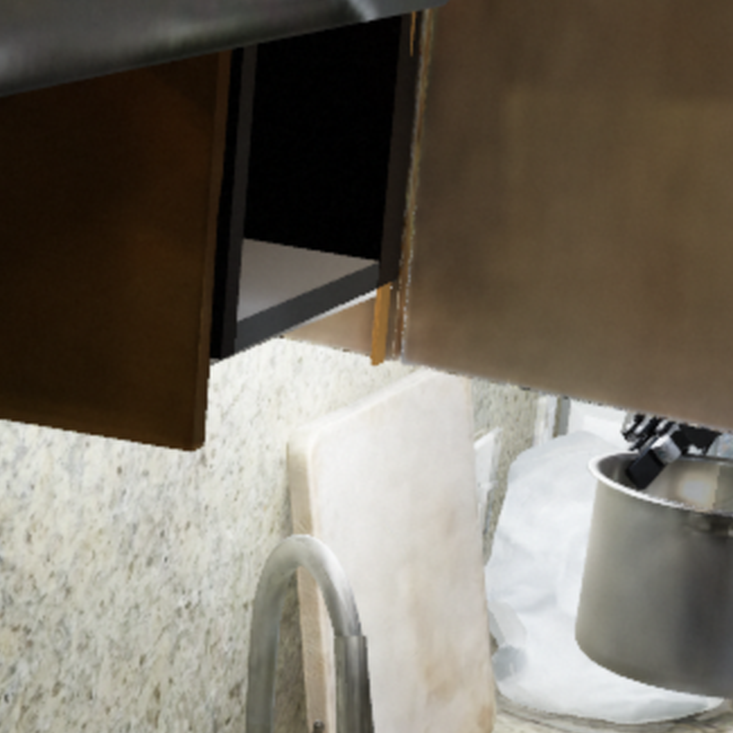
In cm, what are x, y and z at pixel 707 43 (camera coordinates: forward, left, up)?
(154.3, -19.2, 18.2)

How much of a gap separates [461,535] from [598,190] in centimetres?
103.9

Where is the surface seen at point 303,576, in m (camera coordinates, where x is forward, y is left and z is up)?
(2.305, 0.053, -0.177)

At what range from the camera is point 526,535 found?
8.899 feet

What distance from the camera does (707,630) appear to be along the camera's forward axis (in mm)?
1862

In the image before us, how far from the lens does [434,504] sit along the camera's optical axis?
2.533m

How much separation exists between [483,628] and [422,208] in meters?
1.061

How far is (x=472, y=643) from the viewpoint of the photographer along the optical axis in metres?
2.616

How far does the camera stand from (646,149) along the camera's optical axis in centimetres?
157.1

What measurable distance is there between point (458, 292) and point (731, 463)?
1.487 feet

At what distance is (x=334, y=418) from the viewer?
7.671ft

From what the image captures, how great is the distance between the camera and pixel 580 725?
2724 mm

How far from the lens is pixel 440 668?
8.350 ft

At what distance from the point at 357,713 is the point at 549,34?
610 mm

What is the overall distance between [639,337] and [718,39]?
0.588 ft

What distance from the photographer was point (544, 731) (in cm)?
269.7

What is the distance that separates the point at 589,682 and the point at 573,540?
0.142 m

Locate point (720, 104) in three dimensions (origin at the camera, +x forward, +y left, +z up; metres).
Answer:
(1.545, -0.200, 0.148)
